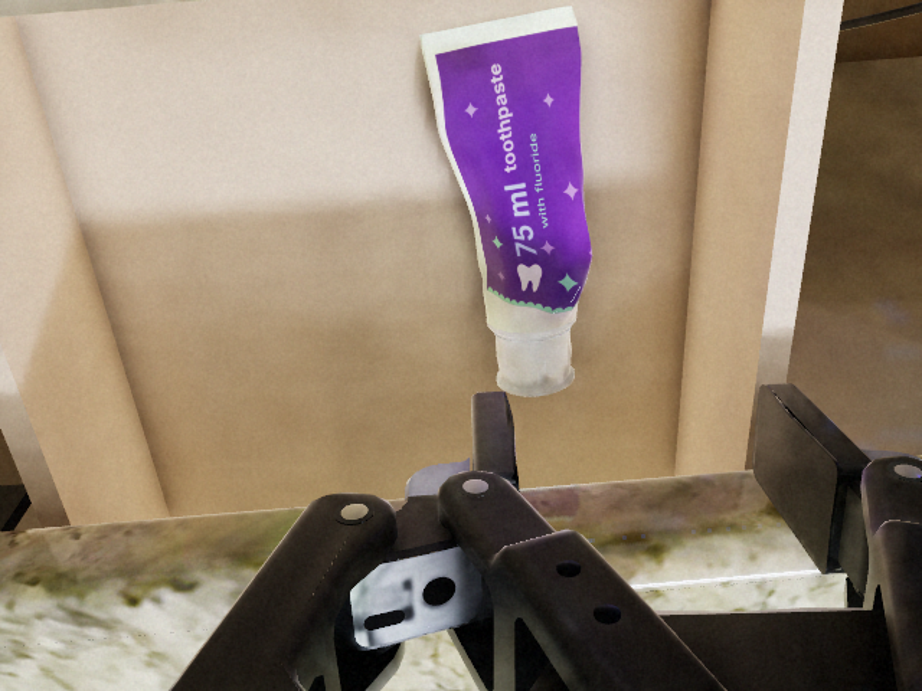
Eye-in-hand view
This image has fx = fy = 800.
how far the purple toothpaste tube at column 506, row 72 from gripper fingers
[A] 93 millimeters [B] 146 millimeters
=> [B] 146 millimeters
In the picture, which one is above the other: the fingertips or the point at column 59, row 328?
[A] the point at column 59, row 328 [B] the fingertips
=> [A] the point at column 59, row 328
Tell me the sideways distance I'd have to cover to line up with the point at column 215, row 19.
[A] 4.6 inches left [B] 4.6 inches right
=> [A] 4.6 inches left
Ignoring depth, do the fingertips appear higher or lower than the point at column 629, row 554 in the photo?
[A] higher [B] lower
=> [A] higher
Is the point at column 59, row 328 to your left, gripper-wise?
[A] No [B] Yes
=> [B] Yes
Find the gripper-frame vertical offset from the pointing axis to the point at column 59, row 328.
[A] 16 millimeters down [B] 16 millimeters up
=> [A] 16 millimeters down
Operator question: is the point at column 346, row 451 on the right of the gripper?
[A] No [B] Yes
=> [A] No
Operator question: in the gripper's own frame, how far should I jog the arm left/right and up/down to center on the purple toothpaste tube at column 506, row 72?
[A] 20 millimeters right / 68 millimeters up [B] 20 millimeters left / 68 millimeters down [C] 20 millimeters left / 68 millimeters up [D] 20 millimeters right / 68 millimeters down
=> [C] 20 millimeters left / 68 millimeters up
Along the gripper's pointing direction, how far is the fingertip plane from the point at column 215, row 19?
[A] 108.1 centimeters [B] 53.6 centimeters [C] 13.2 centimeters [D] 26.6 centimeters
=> [C] 13.2 centimeters
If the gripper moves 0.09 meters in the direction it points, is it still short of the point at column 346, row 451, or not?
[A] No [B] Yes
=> [B] Yes
